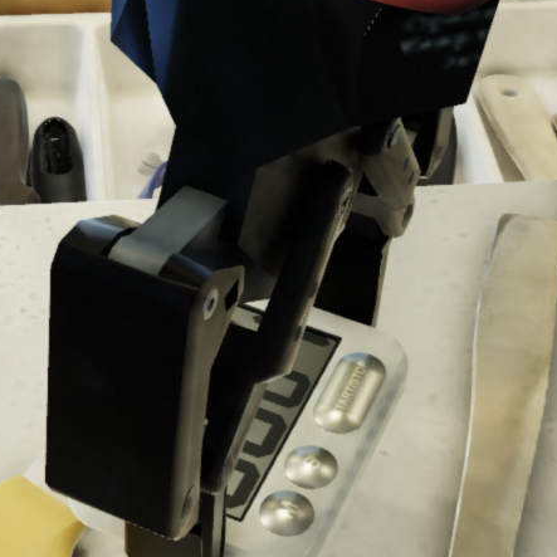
the surface at [278, 147] depth from viewpoint = 24.9 cm
foreground pick, the surface at [10, 397] vs the wooden utensil at pixel [524, 127] = the surface at [10, 397]
the surface at [230, 14] observed depth = 23.7 cm
distance the wooden utensil at pixel [524, 127] to the surface at [218, 396] = 53.0 cm
the surface at [454, 193] depth (from camera) = 51.3 cm
closer: the surface at [218, 396] or the surface at [4, 435] = the surface at [218, 396]
lens-to-surface at [336, 42] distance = 23.8 cm
